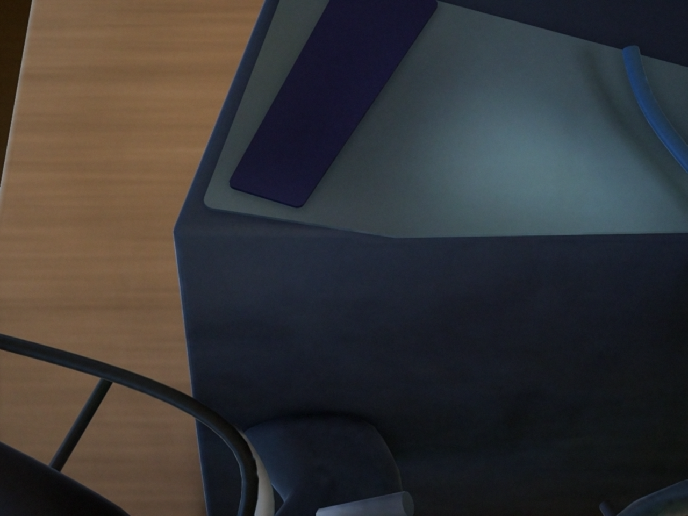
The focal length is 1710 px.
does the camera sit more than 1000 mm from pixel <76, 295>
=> nope
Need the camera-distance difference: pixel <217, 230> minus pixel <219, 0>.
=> Roughly -341 mm.
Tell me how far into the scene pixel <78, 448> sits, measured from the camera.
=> Around 669 mm.
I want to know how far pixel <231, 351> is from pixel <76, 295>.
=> I'd say 208 mm.
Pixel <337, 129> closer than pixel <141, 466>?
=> yep
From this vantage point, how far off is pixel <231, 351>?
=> Estimated at 516 mm.
